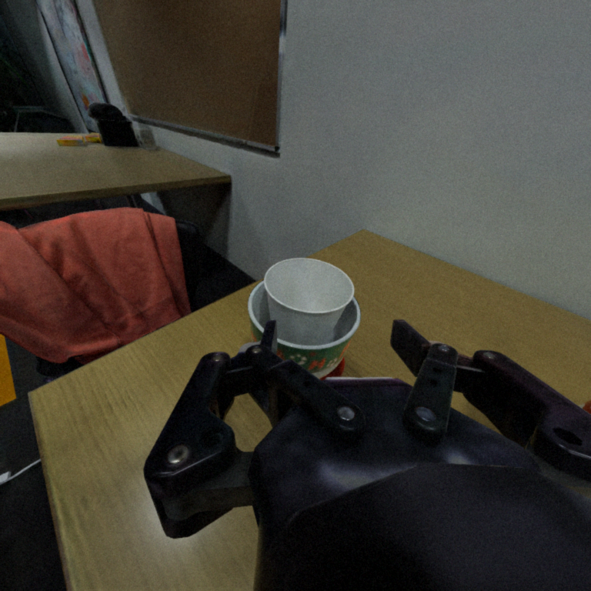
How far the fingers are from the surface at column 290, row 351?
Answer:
0.048 m
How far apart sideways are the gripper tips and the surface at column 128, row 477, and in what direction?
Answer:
0.210 m left
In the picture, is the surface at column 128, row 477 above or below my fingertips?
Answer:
below
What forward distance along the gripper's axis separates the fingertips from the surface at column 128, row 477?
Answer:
0.010 m
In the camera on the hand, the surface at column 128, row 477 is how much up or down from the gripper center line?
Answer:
0.188 m down
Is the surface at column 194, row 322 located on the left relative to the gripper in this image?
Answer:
yes
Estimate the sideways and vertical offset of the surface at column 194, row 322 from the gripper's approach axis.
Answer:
0.217 m left, 0.101 m down
